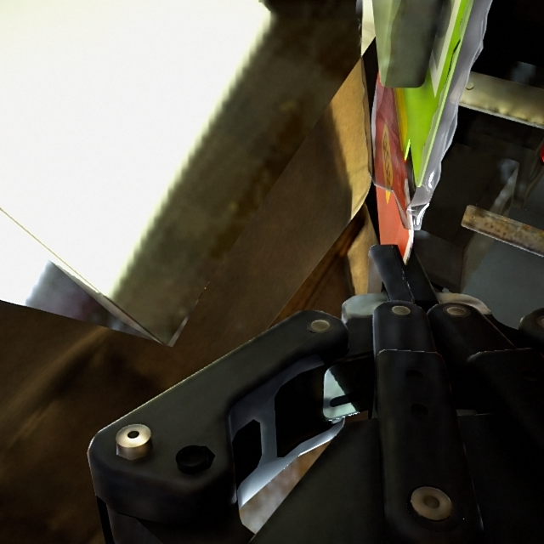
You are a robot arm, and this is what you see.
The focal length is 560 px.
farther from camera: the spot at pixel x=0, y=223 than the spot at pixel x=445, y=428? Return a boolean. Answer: true
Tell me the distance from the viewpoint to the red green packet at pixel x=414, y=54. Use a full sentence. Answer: The camera sees the red green packet at pixel x=414, y=54 at a depth of 10.5 centimeters.
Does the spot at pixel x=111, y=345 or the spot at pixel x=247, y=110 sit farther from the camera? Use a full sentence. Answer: From the camera's viewpoint, the farther of the spot at pixel x=111, y=345 and the spot at pixel x=247, y=110 is the spot at pixel x=111, y=345.
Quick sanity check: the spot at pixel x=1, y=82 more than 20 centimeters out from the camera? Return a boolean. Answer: false
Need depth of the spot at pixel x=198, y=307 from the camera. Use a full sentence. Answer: The z-distance from the camera to the spot at pixel x=198, y=307 is 29.7 centimeters.
